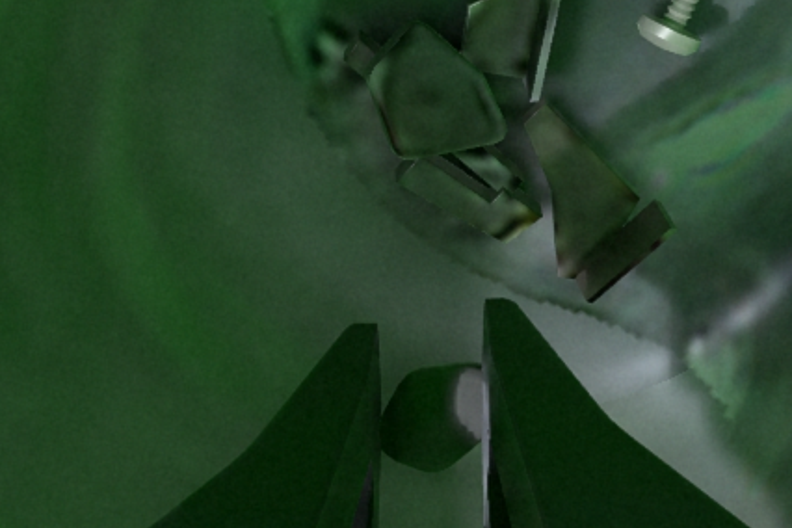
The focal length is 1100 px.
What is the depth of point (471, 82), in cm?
13.3
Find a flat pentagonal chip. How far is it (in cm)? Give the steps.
Position in the image: (452, 118)
Endpoints: (407, 21), (453, 152)
Size in the image = √((453 - 407)² + (152 - 21)²) = 139 px
Actual size ≈ 1.7 cm
Distance from the camera = focal length · actual size / size in the image = 1100 · 1.7 / 139 = 13.5 cm
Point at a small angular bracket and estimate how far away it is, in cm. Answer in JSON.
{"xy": [586, 186], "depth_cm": 14.5}
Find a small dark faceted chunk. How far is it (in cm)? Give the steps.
Position in the image: (434, 413)
Endpoints: (431, 364), (431, 472)
Size in the image = 472 - 364 = 108 px
Actual size ≈ 1.2 cm
Distance from the camera = focal length · actual size / size in the image = 1100 · 1.2 / 108 = 12.2 cm
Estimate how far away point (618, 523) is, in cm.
6.5
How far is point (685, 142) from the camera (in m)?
0.146
